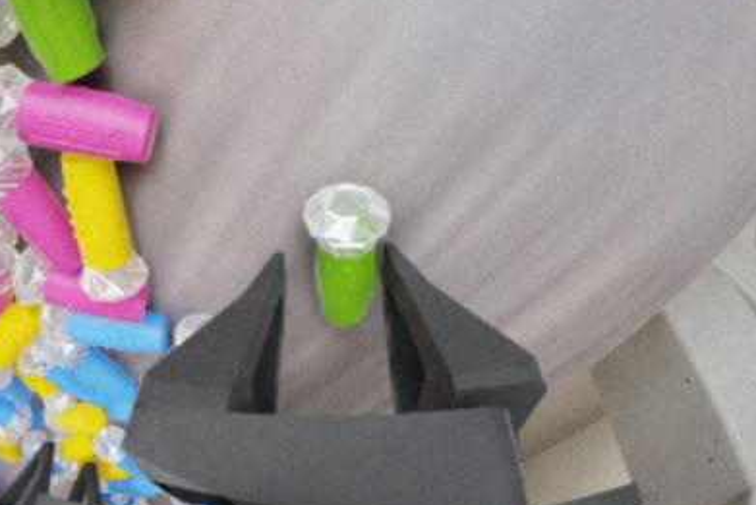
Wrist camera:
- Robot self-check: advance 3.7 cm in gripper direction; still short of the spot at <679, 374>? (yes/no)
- Yes
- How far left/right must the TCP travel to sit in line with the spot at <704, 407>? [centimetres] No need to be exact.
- Right by 37 cm
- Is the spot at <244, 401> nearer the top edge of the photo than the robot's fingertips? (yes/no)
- No
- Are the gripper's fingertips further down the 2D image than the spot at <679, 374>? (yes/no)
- No
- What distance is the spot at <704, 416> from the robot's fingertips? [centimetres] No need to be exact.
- 44 cm
